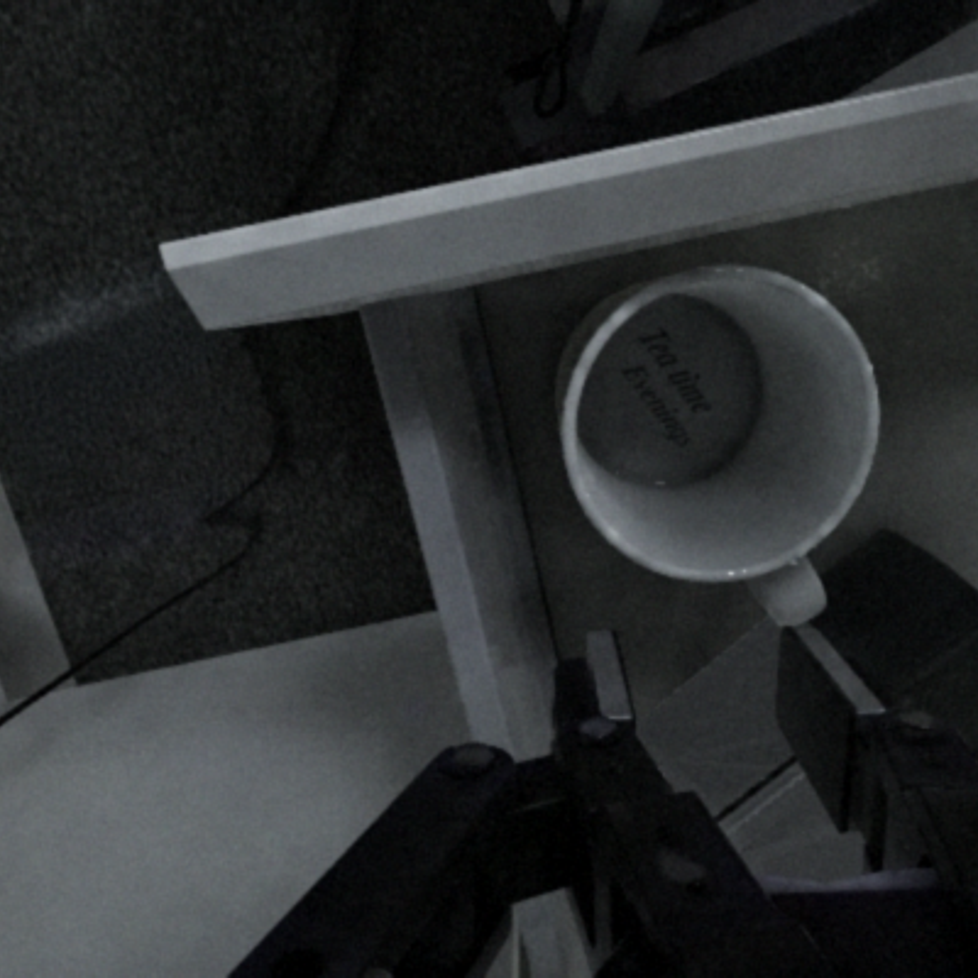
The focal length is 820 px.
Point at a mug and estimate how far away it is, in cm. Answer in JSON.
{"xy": [729, 409], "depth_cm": 31.9}
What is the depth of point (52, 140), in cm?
92.2
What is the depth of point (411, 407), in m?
0.252
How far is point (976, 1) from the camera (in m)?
0.943
